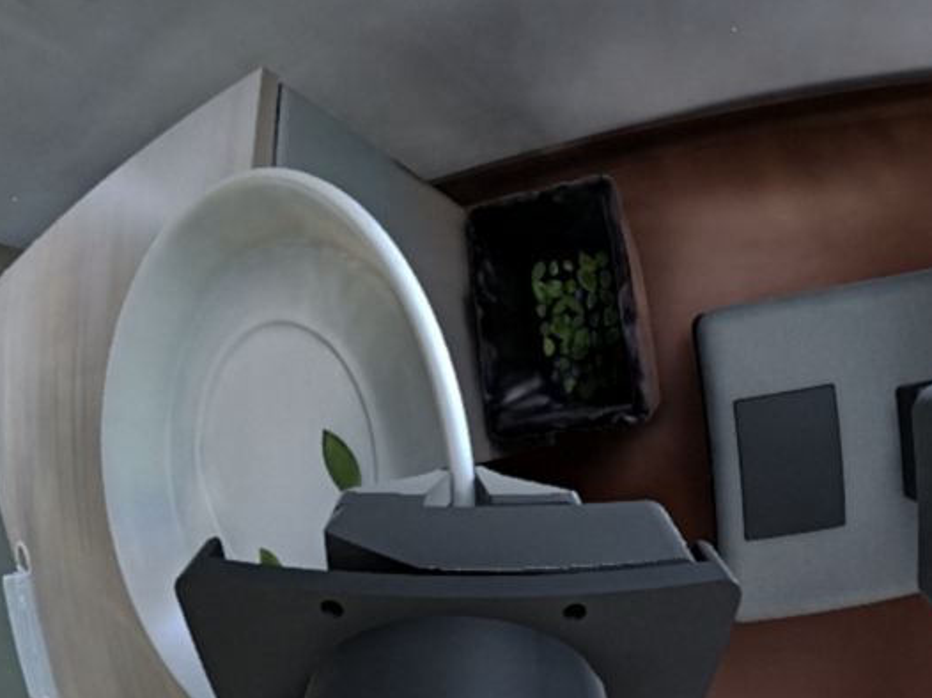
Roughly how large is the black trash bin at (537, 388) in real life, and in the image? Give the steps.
True size ≈ 31.1 cm
Opposite edges: (546, 189), (576, 430)
Size in pixels = √((576 - 546)² + (430 - 189)²) = 243 px
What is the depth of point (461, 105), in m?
0.77
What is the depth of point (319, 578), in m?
0.08
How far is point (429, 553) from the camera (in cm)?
9.3
